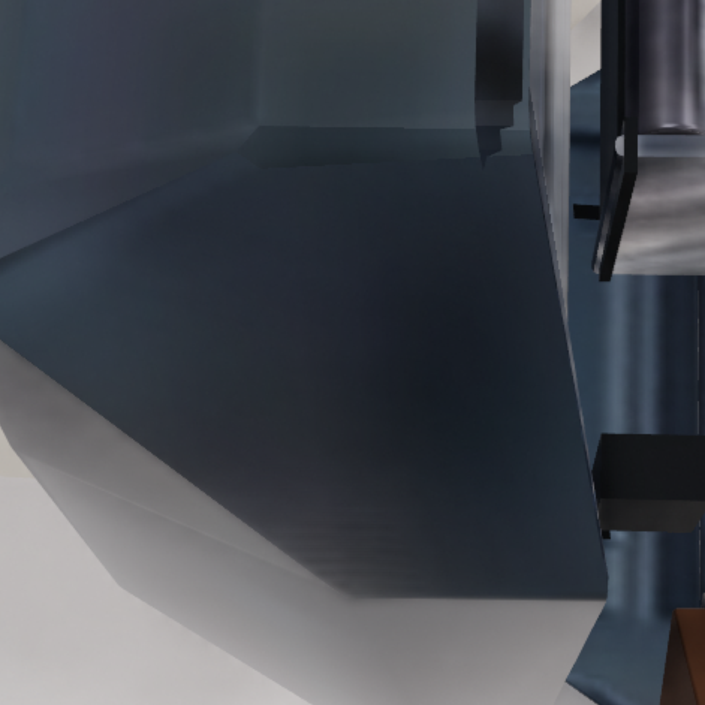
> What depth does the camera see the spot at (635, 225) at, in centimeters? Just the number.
11.4
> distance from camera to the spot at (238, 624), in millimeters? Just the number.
177
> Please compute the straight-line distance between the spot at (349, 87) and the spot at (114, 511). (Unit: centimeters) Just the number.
5.9
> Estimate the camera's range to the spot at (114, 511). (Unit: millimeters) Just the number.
144
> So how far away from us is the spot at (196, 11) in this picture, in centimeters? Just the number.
10.2
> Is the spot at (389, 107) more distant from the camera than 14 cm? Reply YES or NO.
NO.
